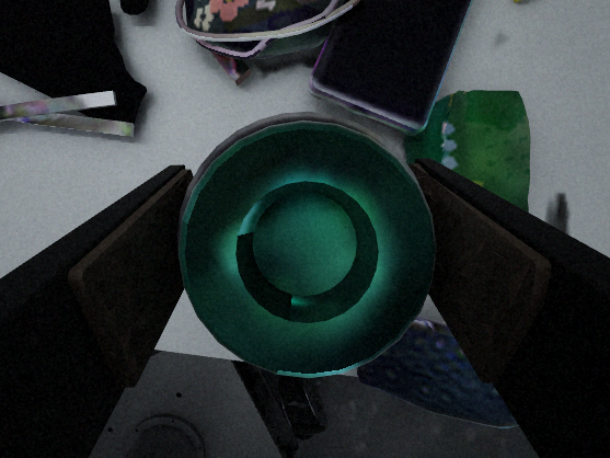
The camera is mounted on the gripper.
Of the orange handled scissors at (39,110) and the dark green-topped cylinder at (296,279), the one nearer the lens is the dark green-topped cylinder.
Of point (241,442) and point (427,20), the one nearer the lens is point (427,20).
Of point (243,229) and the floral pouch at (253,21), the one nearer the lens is point (243,229).
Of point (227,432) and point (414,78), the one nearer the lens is point (414,78).
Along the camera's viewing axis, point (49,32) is 17.3 centimeters out.
